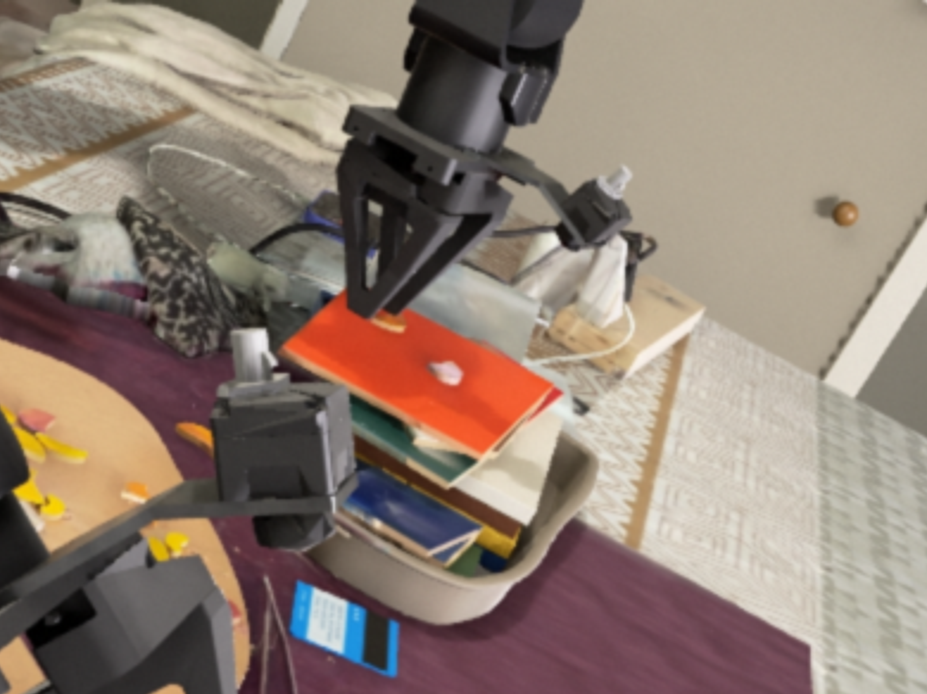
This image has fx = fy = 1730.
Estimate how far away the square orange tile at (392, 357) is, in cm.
95.9
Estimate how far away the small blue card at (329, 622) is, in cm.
82.7
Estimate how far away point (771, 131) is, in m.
2.21
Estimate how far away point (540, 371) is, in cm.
127.0
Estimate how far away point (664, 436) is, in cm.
128.4
